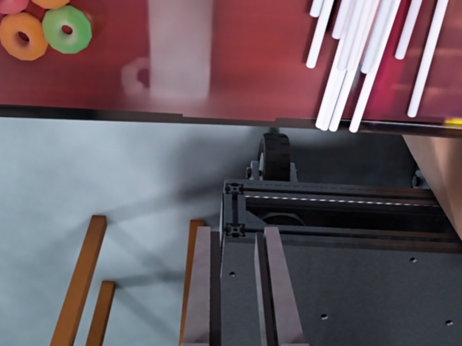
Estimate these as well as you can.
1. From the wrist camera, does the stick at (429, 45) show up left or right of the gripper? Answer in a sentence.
I'd say right.
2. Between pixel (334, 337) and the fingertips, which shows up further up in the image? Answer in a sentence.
The fingertips are further up in the image.
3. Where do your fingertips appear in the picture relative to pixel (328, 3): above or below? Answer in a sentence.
In the picture, the fingertips are below pixel (328, 3).
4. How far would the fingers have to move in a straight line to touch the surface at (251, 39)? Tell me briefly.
81mm from the fingertips.
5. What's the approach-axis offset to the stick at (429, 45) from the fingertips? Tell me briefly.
The stick at (429, 45): 65mm.
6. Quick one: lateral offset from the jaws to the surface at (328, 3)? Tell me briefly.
Should be 32mm to the right.
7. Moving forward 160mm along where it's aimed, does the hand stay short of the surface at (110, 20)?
No.
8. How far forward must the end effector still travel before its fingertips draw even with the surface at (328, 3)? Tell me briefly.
Approx. 62mm.
